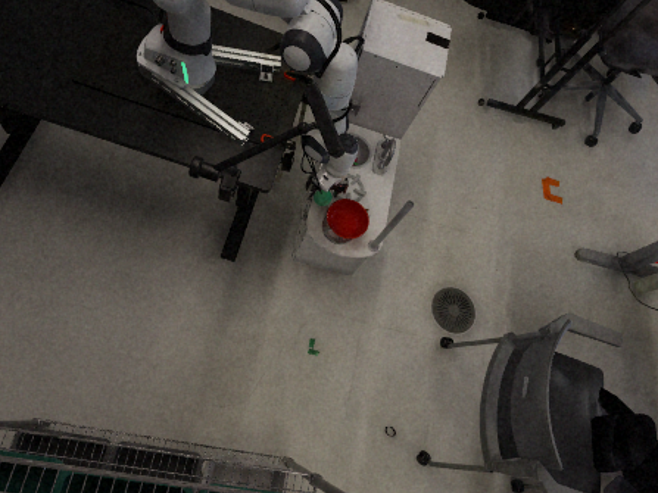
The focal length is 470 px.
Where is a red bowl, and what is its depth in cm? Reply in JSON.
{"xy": [356, 221], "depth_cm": 176.4}
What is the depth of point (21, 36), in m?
1.38
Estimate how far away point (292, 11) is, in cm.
107.8
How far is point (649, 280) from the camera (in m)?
2.50
